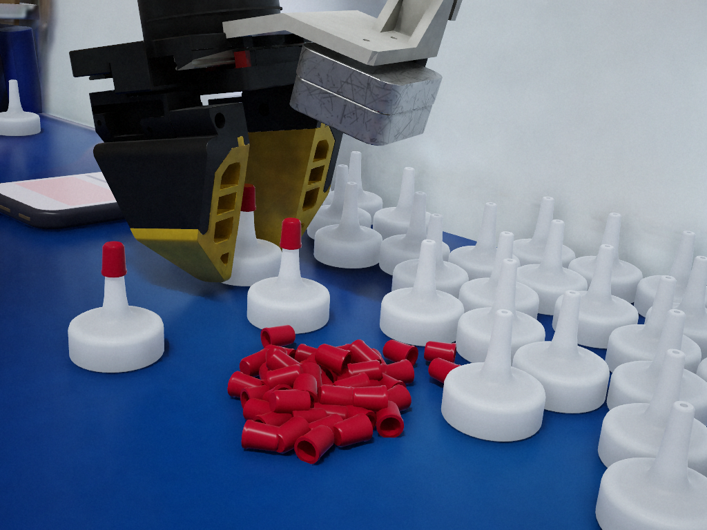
<question>The white nozzle at pixel [402, 315] or the spot at [504, 374]: which one is farther away from the camera?</question>
<answer>The white nozzle at pixel [402, 315], it's more distant.</answer>
<question>Quick one: depth of the spot at [35, 354]?</question>
<answer>Roughly 29.9 centimetres.</answer>
<question>Which is the closer of the two, the spot at [236, 437] or the spot at [173, 21]?</question>
<answer>The nearer one is the spot at [236, 437].</answer>
<question>The white nozzle at pixel [402, 315] and the spot at [35, 354]: distance?</question>
<answer>About 13.1 centimetres, straight-line.</answer>
<question>Need to know the nearer one: the spot at [546, 508] or the spot at [335, 267].</question>
<answer>Should be the spot at [546, 508].</answer>
<question>Give me the range from the camera to the spot at [282, 359].</question>
<answer>It's roughly 28.0 centimetres from the lens.</answer>
